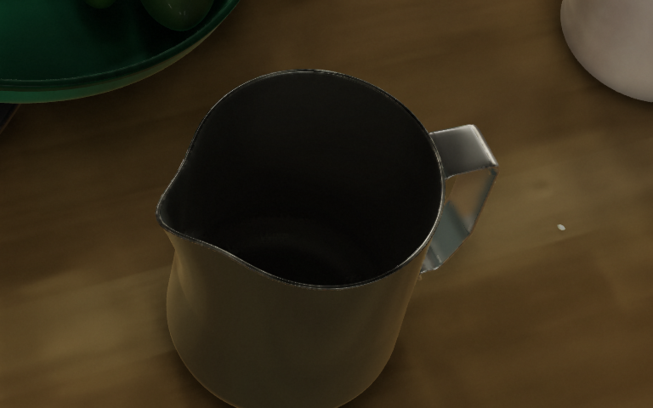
* **line length the silver metal pitcher at pixel (312, 315) to the spot at (452, 75):** 16.2 cm
* **range to the silver metal pitcher at pixel (312, 315):** 37.0 cm
* **the spot at (309, 57) camera depth:** 50.2 cm
* **more distant: the spot at (228, 300) or the spot at (130, 146):** The spot at (130, 146)
* **the spot at (51, 195) depth value:** 45.9 cm
